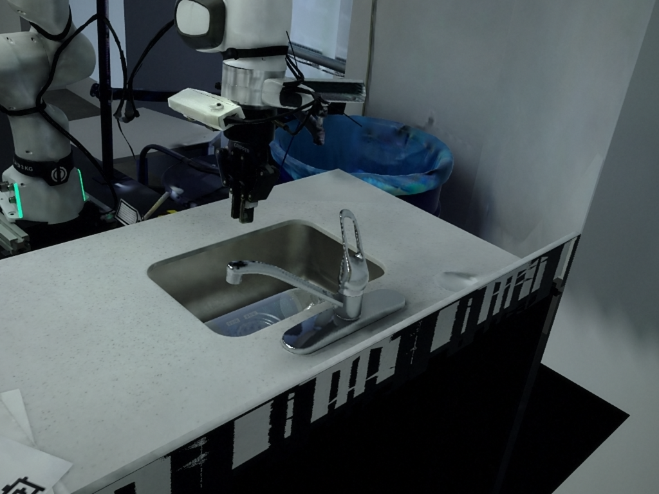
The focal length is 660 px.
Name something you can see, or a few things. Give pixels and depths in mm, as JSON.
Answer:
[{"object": "tap lever", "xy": [352, 278], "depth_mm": 1011}, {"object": "faucet base plate", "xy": [302, 340], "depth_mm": 996}, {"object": "chrome faucet", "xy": [234, 271], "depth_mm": 904}]

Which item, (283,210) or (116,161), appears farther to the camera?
(116,161)

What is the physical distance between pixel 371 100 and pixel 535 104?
33.45 inches

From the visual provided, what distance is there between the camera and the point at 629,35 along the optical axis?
43.32 inches

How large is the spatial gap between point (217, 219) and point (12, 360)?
1.719 ft

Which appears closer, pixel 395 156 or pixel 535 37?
pixel 535 37

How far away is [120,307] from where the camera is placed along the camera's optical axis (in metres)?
1.044

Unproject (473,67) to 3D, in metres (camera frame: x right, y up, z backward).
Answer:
(0.431, 0.539, -1.985)

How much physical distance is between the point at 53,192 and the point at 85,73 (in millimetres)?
260

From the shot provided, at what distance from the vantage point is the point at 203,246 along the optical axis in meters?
1.238

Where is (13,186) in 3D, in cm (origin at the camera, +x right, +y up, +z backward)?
(-67.7, 12.9, -142.2)

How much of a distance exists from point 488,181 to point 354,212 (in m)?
0.647

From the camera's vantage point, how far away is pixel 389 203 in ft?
4.891

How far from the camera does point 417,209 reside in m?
1.479

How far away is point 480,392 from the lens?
146.3cm

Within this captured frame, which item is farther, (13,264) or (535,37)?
(535,37)

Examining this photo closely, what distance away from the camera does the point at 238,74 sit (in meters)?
0.884

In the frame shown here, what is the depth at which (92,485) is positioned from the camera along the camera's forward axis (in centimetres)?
62.1
